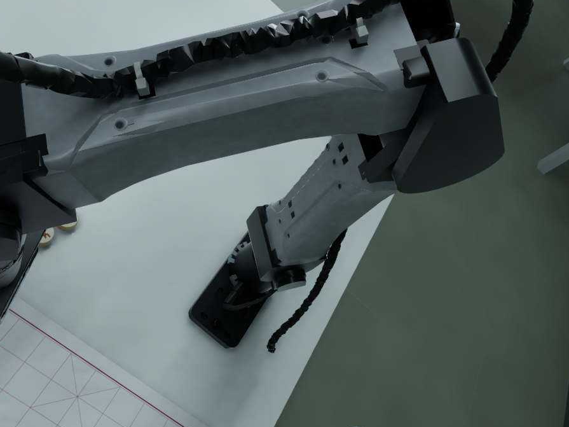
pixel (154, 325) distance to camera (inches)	22
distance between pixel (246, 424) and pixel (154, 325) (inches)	6
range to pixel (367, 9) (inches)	8
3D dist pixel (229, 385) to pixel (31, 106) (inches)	17
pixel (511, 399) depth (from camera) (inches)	74
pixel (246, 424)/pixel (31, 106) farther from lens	pixel (246, 424)
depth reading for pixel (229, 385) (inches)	22
